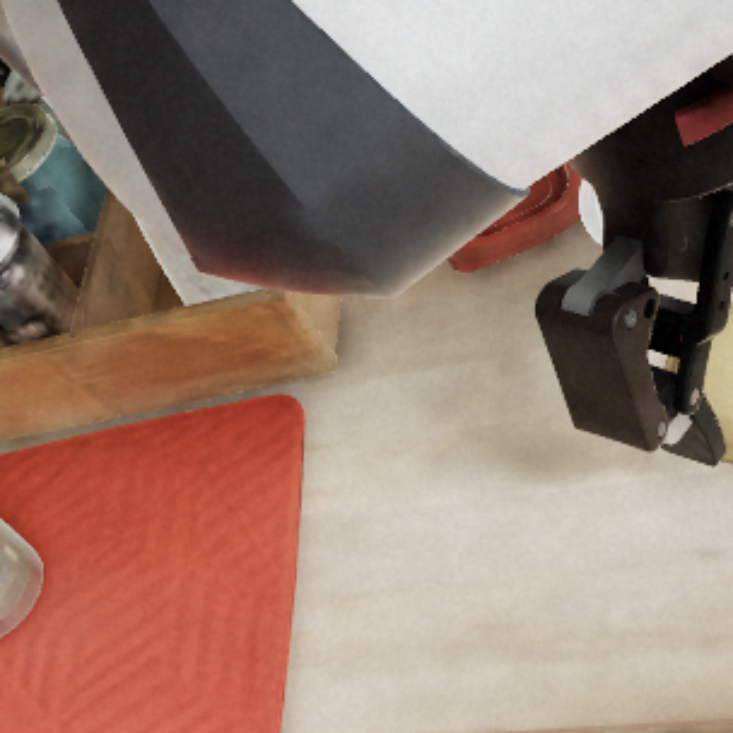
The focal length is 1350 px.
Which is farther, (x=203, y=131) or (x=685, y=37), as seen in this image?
(x=685, y=37)

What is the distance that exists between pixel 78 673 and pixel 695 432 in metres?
0.257

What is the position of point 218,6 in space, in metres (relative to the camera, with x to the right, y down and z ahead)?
(-0.017, -0.042, 0.163)

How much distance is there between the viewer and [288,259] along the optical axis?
19.5 centimetres

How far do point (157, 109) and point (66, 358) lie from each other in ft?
1.358

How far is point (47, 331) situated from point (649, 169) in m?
0.322

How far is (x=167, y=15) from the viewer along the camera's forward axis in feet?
0.528

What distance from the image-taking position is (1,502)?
601mm

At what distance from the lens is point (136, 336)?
0.559m

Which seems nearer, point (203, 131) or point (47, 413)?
point (203, 131)

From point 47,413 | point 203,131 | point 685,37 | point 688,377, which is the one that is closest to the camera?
point 203,131

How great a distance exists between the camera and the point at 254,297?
0.538 meters

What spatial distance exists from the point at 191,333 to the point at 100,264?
0.222 feet

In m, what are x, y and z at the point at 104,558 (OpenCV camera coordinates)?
(-0.108, 0.079, 0.555)

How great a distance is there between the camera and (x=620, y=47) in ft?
0.621

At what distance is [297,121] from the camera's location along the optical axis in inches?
6.86

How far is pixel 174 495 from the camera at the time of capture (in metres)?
0.560

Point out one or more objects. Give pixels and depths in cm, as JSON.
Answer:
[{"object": "red mat", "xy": [138, 582], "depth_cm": 54.0}]
